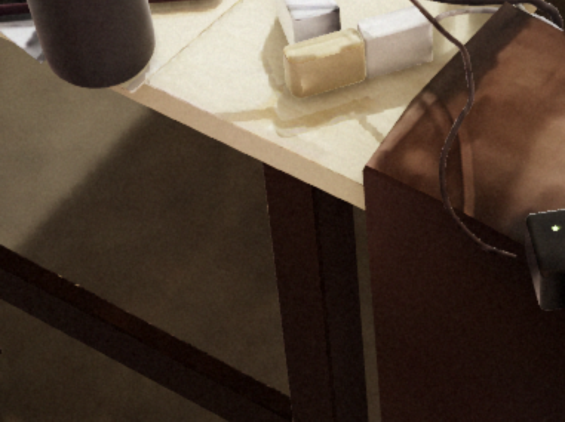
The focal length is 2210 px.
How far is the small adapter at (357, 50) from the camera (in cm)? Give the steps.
Physical size ≈ 9.0 cm
Opposite edges: (284, 72), (431, 30)
Size in pixels = √((431 − 284)² + (72 − 30)²) = 153 px
Depth = focal length × physical size / size in pixels = 2210 × 9.0 / 153 = 130.0 cm
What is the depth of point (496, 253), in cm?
115.2
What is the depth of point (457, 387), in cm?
132.7
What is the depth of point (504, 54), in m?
1.279
